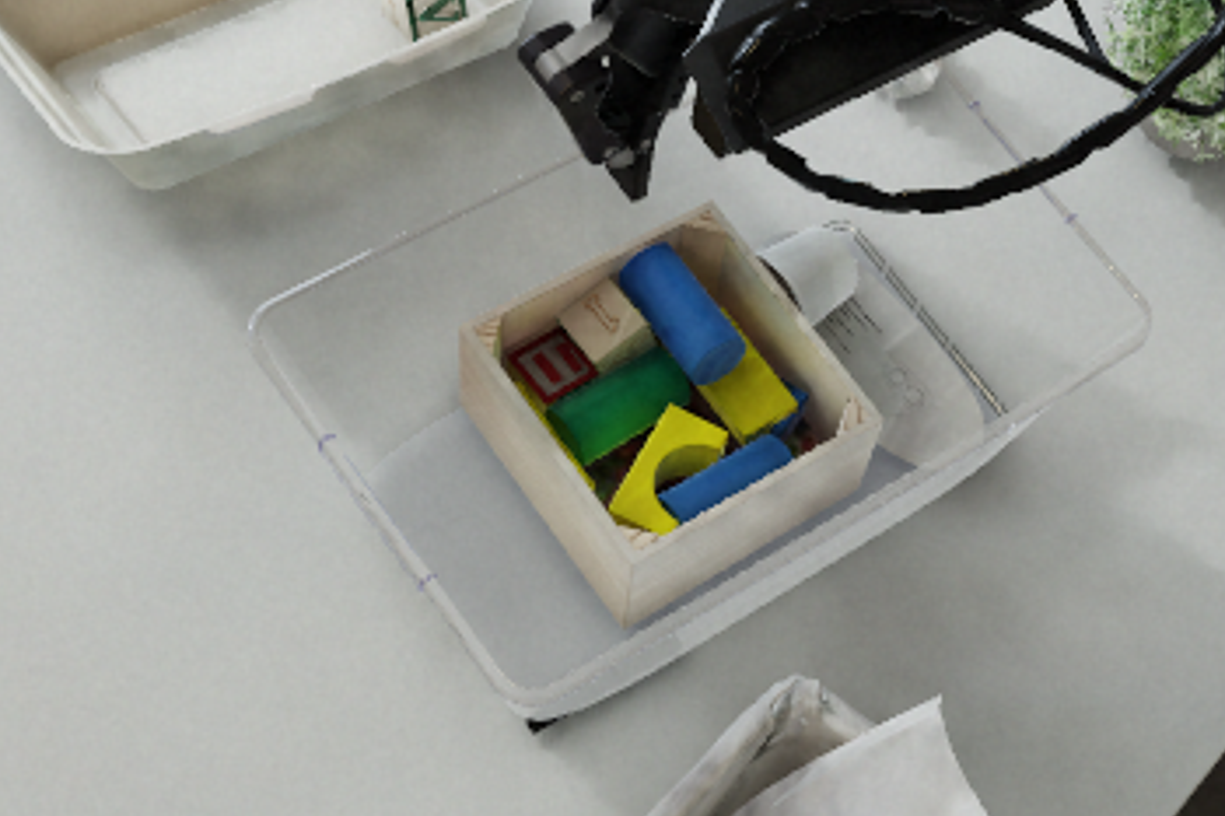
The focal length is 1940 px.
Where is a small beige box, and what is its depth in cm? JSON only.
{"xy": [649, 579], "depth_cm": 81.7}
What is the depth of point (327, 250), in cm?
89.9
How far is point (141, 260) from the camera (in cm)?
87.8
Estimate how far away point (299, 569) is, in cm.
83.4
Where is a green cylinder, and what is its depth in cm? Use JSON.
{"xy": [635, 404], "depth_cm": 85.3}
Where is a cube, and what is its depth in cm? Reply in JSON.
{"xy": [607, 341], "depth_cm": 85.2}
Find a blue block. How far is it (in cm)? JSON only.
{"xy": [642, 278], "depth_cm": 85.6}
